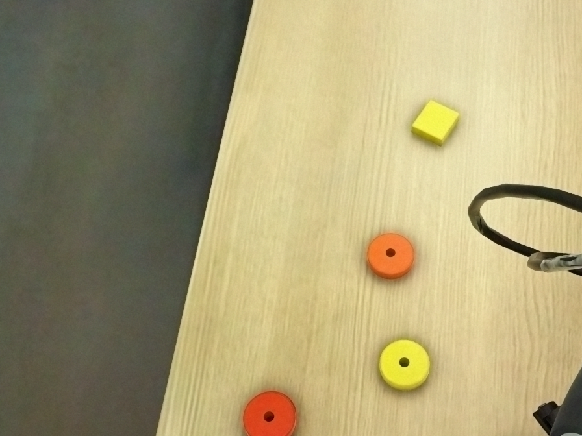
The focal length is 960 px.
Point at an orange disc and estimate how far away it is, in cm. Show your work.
Pixel: (389, 268)
Edges: (367, 256), (414, 256)
Apparent span = 414 - 367 = 47 px
True span ~ 3.6 cm
Depth = focal length * true span / apparent span = 960 * 3.6 / 47 = 73.5 cm
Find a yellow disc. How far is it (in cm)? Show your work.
Pixel: (406, 377)
Edges: (404, 339), (404, 390)
Apparent span = 390 - 339 = 51 px
True span ~ 3.7 cm
Depth = focal length * true span / apparent span = 960 * 3.7 / 51 = 69.6 cm
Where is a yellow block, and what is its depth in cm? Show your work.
Pixel: (430, 121)
Edges: (427, 140), (443, 105)
Apparent span = sqrt((443 - 427)**2 + (140 - 105)**2) = 38 px
True span ~ 3.3 cm
Depth = focal length * true span / apparent span = 960 * 3.3 / 38 = 83.4 cm
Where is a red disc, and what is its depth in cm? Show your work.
Pixel: (254, 423)
Edges: (243, 413), (295, 413)
Apparent span = 295 - 243 = 52 px
True span ~ 3.6 cm
Depth = focal length * true span / apparent span = 960 * 3.6 / 52 = 66.5 cm
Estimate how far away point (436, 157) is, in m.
0.80
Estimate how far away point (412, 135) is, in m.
0.81
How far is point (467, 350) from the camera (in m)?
0.71
